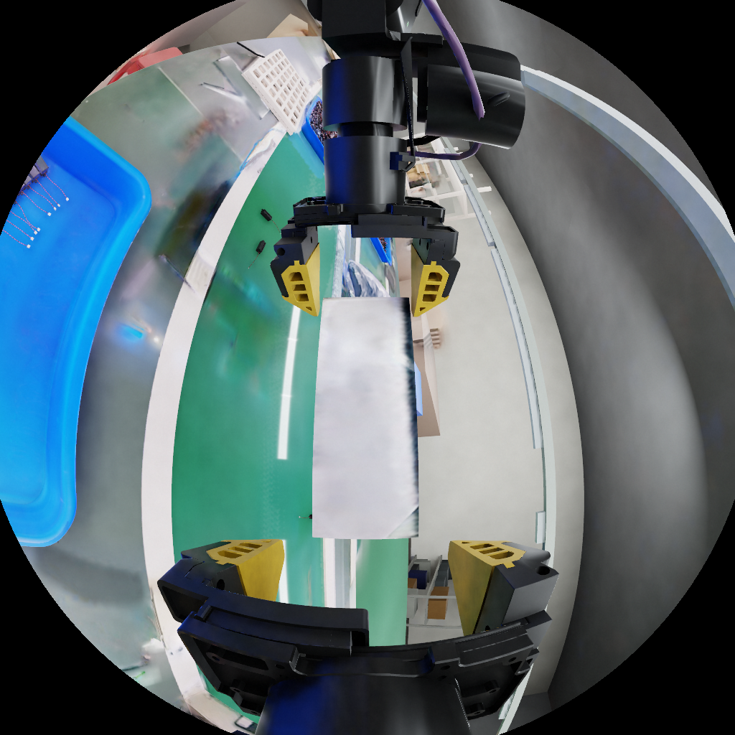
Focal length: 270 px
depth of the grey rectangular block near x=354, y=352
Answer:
~8.6 inches
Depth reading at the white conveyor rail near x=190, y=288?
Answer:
~11.2 inches
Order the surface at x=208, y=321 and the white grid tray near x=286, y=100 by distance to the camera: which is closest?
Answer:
the surface at x=208, y=321
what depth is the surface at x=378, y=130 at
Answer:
~4.8 inches
